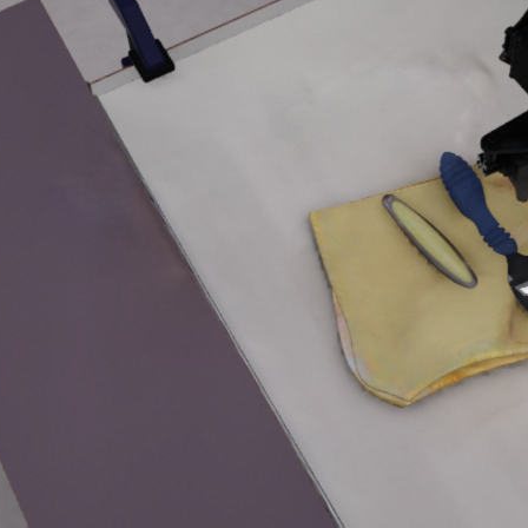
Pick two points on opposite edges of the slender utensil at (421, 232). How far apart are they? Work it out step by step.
True span ≈ 9.1 cm
Edge pixels: (384, 195), (474, 286)
Apparent span = √((474 - 384)² + (286 - 195)²) = 128 px
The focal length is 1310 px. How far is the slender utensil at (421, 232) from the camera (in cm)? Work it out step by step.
Depth = focal length × true span / apparent span = 1310 × 9.1 / 128 = 93.1 cm
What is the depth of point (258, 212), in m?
0.936
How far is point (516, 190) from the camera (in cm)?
77.7
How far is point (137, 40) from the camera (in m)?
1.003
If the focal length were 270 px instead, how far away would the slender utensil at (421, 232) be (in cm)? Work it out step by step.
Depth = focal length × true span / apparent span = 270 × 9.1 / 128 = 19.2 cm
